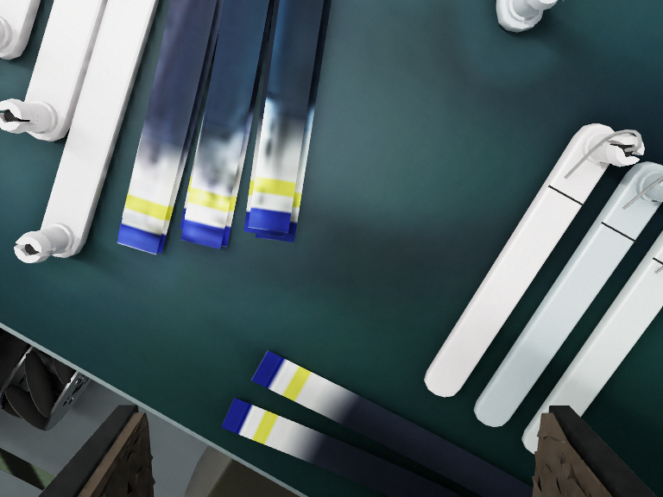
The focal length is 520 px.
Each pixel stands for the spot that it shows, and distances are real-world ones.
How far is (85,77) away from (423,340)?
0.139m

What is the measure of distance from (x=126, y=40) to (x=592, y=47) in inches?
5.63

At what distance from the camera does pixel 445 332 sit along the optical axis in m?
0.185

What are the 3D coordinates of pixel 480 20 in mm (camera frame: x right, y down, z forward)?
(46, -70, 161)

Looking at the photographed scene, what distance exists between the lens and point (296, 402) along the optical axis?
191mm

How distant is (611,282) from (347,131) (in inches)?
4.12

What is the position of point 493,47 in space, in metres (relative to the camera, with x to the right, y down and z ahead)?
(0.050, -0.063, 0.163)

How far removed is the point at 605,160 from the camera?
0.154 meters

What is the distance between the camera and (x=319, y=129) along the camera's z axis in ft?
0.553

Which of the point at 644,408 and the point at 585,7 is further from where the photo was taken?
the point at 644,408

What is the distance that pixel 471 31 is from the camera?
0.162 m

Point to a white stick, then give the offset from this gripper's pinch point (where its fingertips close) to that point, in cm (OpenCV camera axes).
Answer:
[83,174], offset (-8.1, -6.8, 5.7)

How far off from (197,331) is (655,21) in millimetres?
179

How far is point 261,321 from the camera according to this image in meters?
0.184

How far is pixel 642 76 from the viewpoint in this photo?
0.542ft

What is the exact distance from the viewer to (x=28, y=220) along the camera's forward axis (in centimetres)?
17.5

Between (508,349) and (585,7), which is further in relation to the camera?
(508,349)

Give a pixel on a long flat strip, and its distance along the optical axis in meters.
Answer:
(385, 433), 0.191 meters
